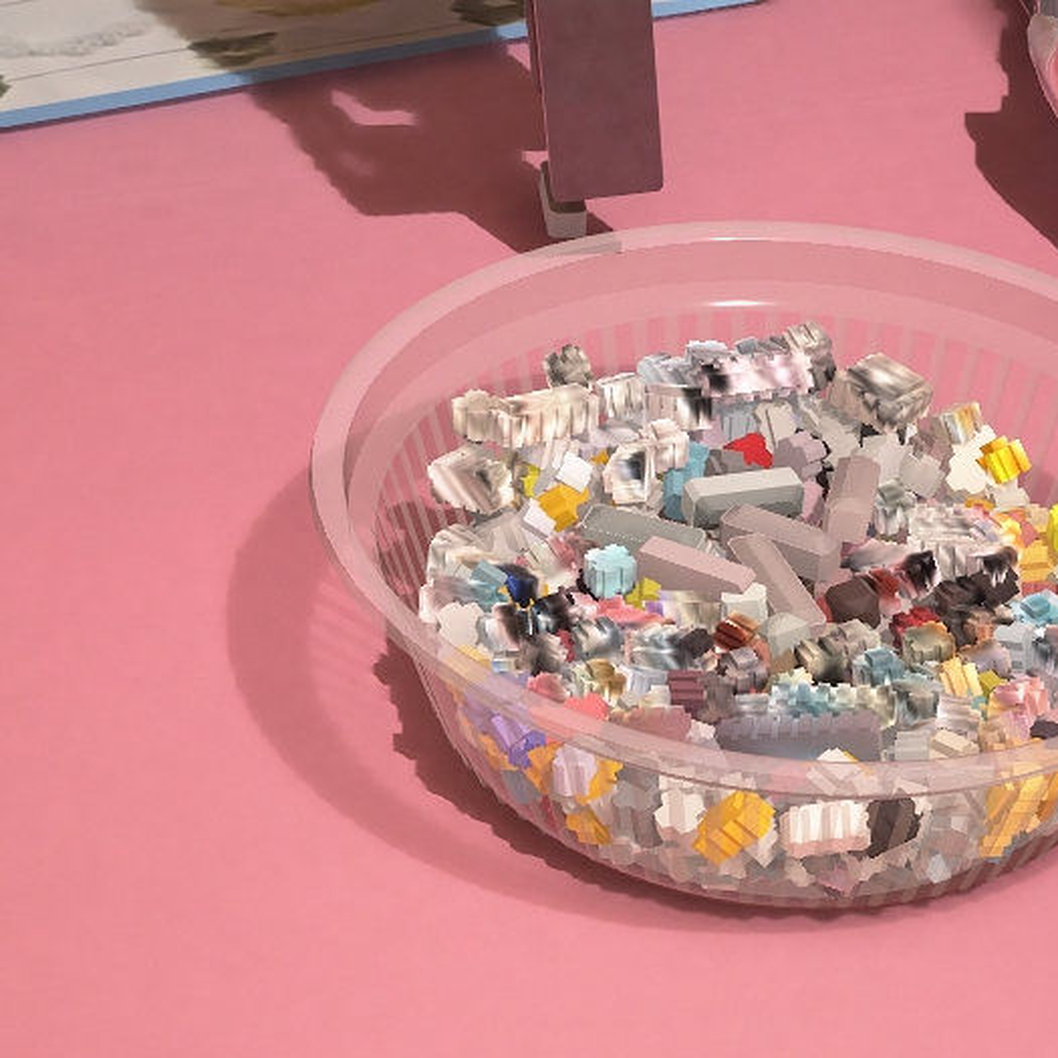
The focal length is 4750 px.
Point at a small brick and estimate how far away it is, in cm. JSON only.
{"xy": [805, 547], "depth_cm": 78.3}
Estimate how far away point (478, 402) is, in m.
0.796
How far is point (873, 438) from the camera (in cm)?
81.4
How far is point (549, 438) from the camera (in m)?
0.797
